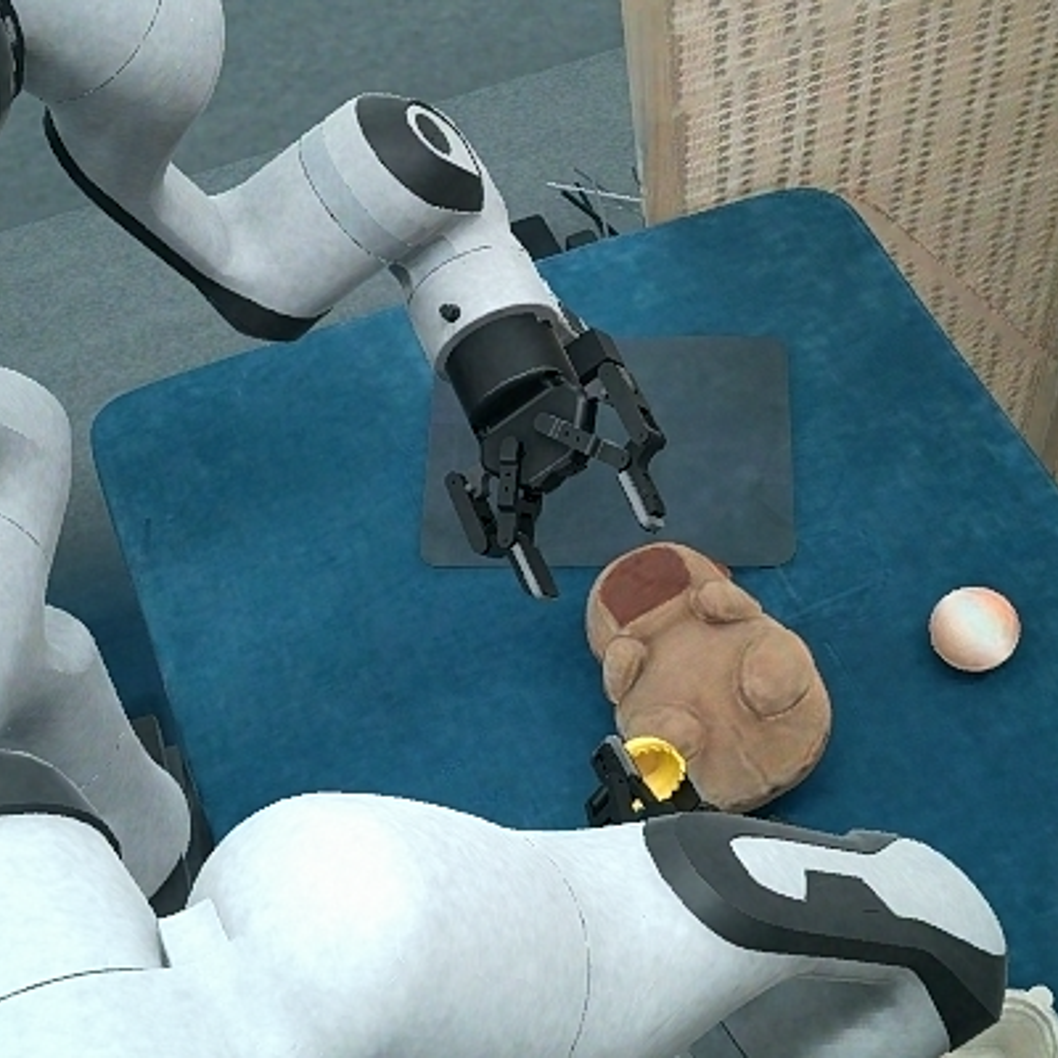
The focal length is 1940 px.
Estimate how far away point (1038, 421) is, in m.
2.227
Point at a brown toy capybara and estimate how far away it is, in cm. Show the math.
Pixel: (752, 704)
Endpoints: (597, 579), (804, 778)
Apparent size = sqrt((804 - 597)**2 + (778 - 579)**2) = 287 px
Actual size ~ 19.9 cm
Distance from the camera = focal length * actual size / apparent size = 1940 * 19.9 / 287 = 134.5 cm
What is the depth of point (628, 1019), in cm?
65.6
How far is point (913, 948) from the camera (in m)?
0.777
